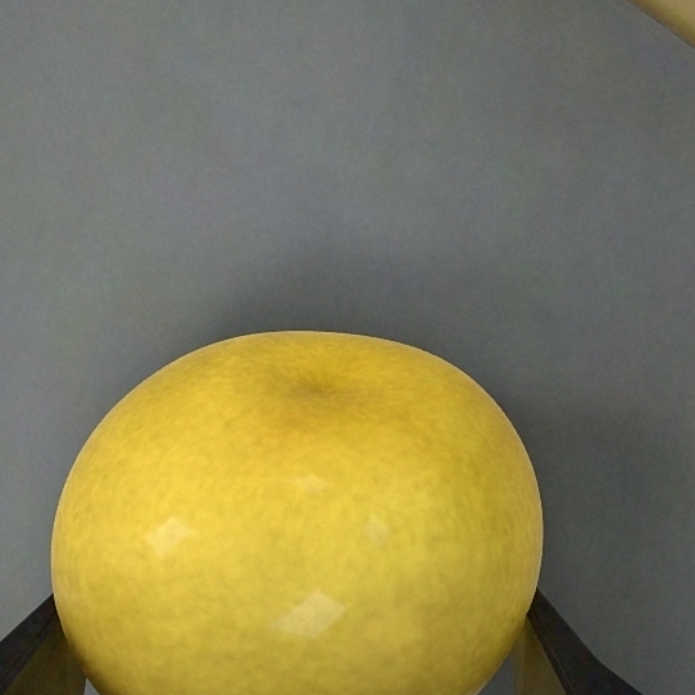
- the point at (x=213, y=473) → the yellow pear @ (x=309, y=478) length: 0.013 m
- the yellow pear @ (x=309, y=478) depth (from camera): 0.125 m
- closer: the point at (x=213, y=473) or the point at (x=173, y=308): the point at (x=213, y=473)
- farthest of the point at (x=37, y=71) and the point at (x=387, y=351): the point at (x=37, y=71)
